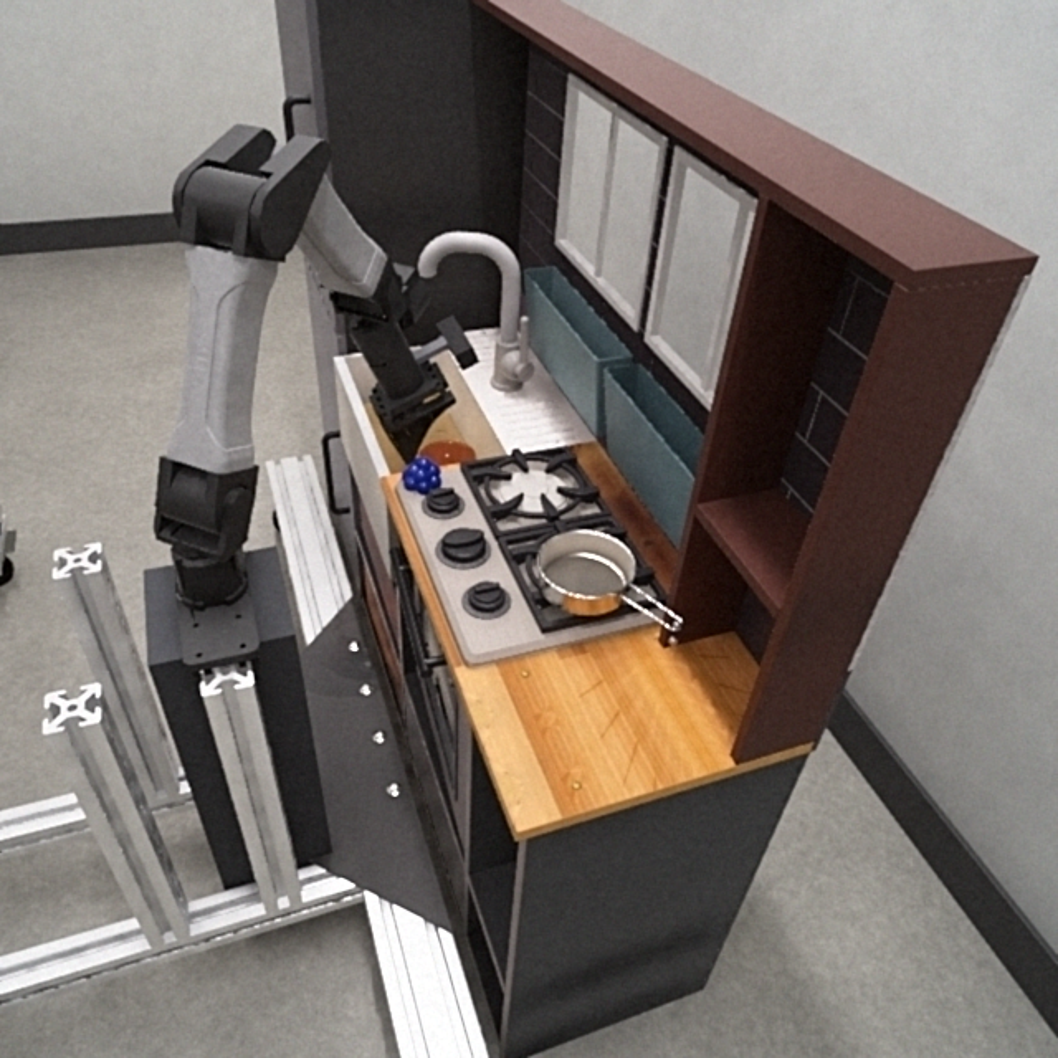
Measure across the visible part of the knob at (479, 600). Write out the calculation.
True span ≈ 5.2 cm
Opposite edges: (461, 600), (510, 600)
Span in the image = 510 − 461 = 49 px
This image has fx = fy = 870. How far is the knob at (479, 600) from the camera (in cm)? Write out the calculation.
Depth = focal length × true span ÷ span in the image = 870 × 5.2 ÷ 49 = 92.3 cm
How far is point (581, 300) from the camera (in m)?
1.133
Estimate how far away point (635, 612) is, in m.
0.912
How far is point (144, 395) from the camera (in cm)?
222.5
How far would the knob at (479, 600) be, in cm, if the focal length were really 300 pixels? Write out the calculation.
Depth = focal length × true span ÷ span in the image = 300 × 5.2 ÷ 49 = 31.8 cm
